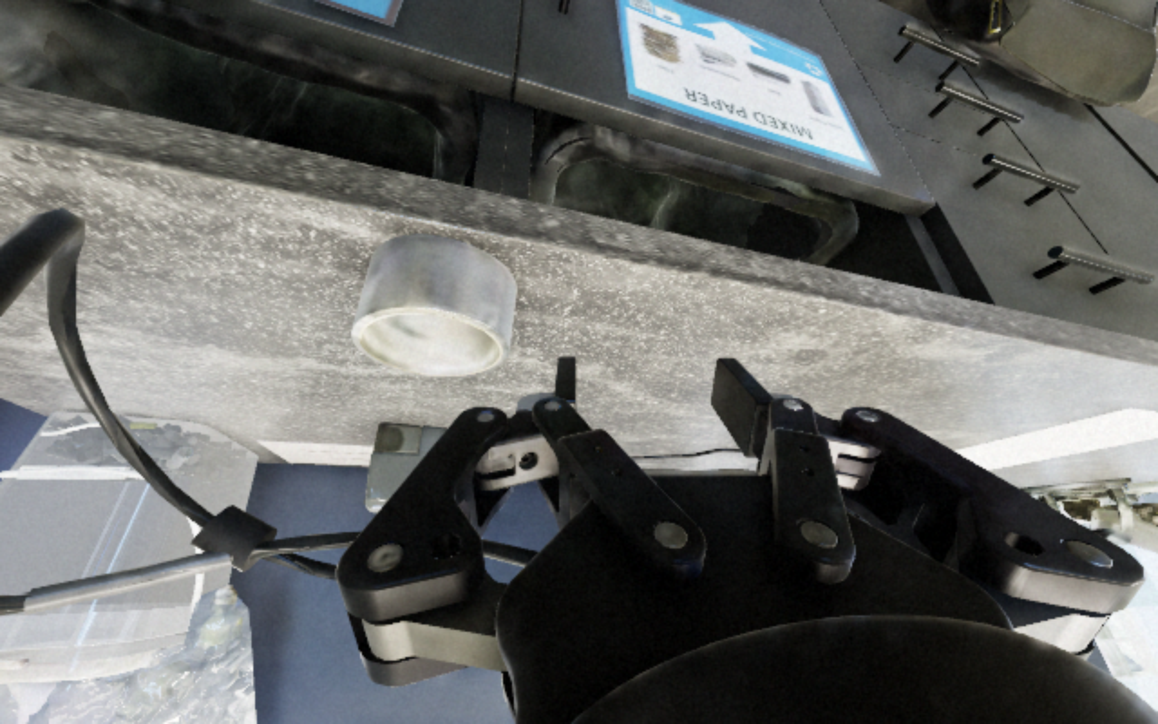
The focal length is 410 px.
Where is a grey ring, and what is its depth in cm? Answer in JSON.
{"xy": [429, 281], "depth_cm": 21.8}
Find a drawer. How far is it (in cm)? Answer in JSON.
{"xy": [1030, 209], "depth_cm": 53.0}
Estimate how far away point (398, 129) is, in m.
0.788
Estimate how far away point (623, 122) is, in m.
0.361
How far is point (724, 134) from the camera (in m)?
0.381
